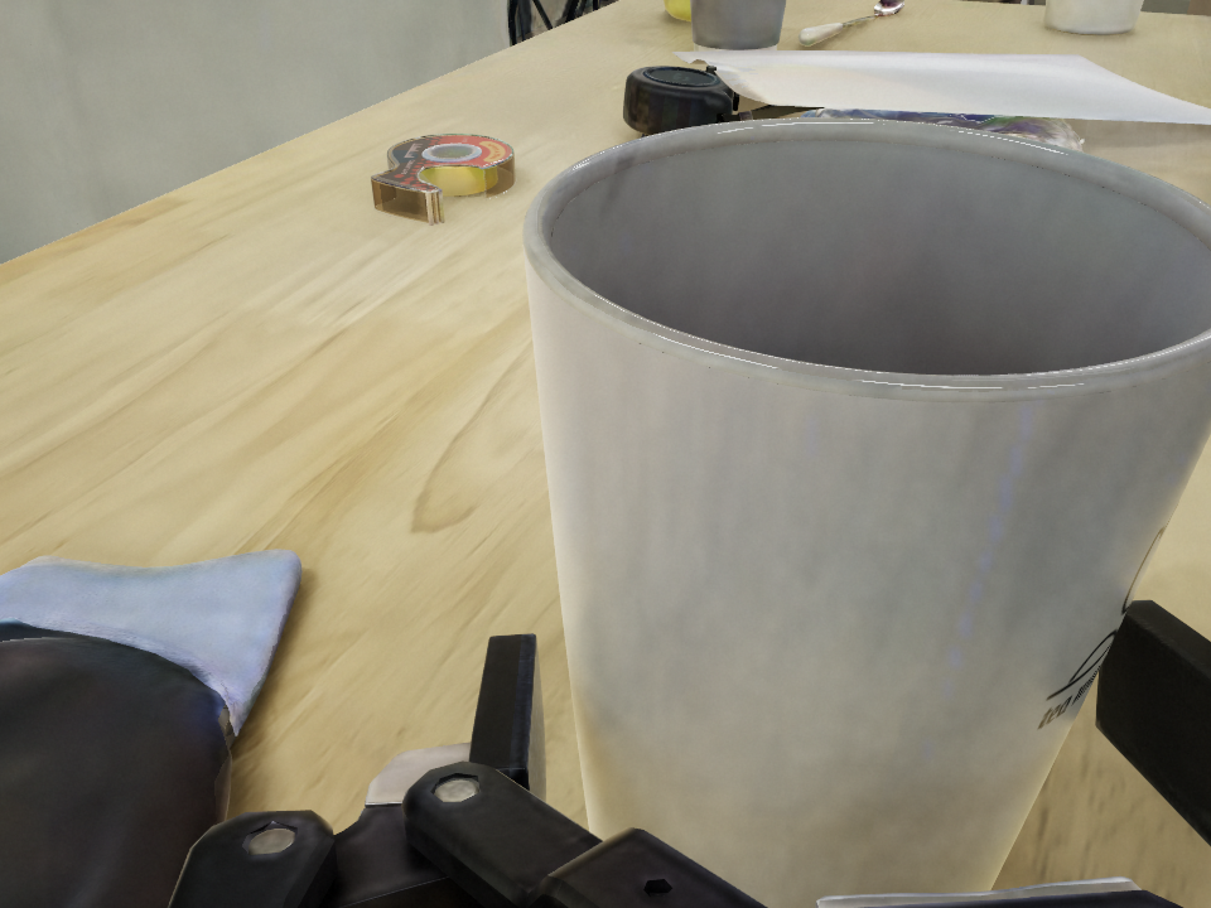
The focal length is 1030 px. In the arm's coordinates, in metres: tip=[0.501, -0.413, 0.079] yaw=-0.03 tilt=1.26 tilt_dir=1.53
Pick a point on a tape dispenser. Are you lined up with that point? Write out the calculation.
Tape dispenser: at (410, 172)
Where the gripper would land if lowered vertically: (780, 806)
Gap right in the image ≈ -0.109 m
Gap up in the image ≈ 0.362 m
Image right, in the arm's axes = (cos(yaw), sin(yaw)) = (cos(-0.03), sin(-0.03)) = (1.000, -0.030)
Image up, in the arm's axes = (-sin(yaw), cos(yaw)) = (0.030, 1.000)
Move = gap right * image right + gap up * image up = -0.109 * (1.000, -0.030) + 0.362 * (0.030, 1.000) = (-0.098, 0.365) m
Goal = tip + move = (0.501, -0.413) + (-0.098, 0.365) = (0.403, -0.048) m
Distance to move = sqrt((-0.098)^2 + 0.365^2) = 0.378 m
Lined up (within 0.02 m)? 0.378 >= 0.02, so no
